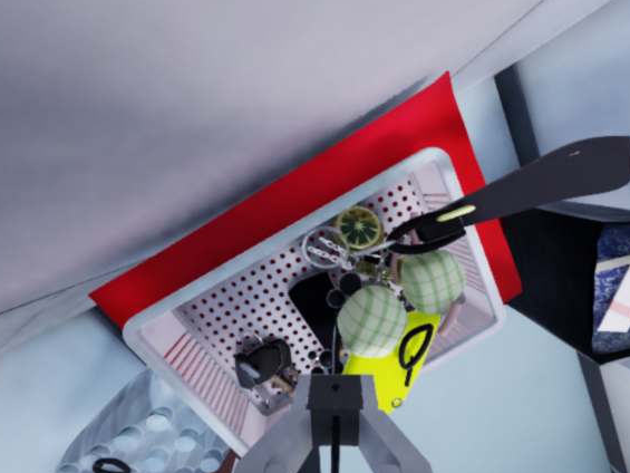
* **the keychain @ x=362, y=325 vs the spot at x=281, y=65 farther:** keychain @ x=362, y=325
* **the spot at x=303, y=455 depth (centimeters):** 7.4
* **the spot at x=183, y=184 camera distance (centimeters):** 13.9
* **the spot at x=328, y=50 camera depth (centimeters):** 8.7
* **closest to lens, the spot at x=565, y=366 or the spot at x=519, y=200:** spot at x=519, y=200
